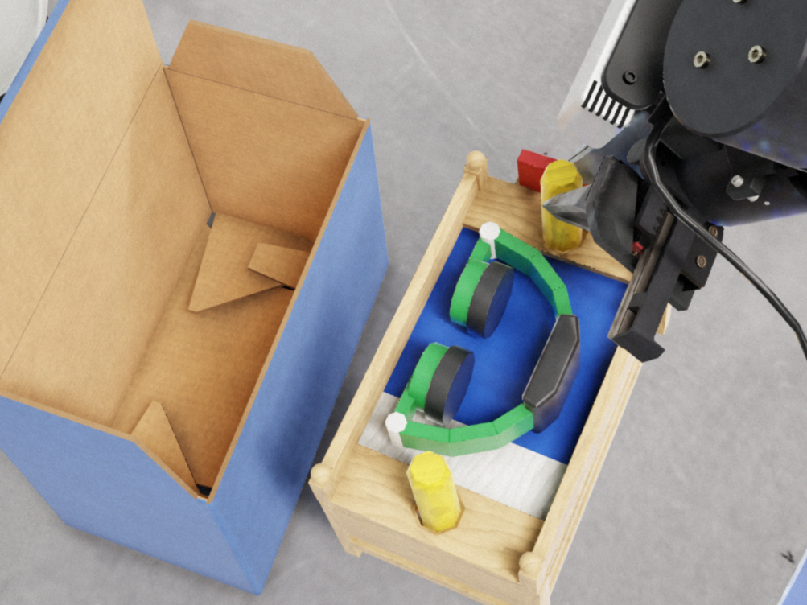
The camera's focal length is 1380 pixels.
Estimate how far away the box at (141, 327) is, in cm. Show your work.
True size ≈ 26.8 cm
Opposite edges: (44, 499), (301, 48)
Apparent size = sqrt((301 - 44)^2 + (499 - 48)^2) = 519 px
Depth = focal length * true size / apparent size = 1380 * 26.8 / 519 = 71.3 cm
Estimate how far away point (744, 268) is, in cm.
47.7
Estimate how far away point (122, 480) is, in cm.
65.0
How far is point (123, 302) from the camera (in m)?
0.789
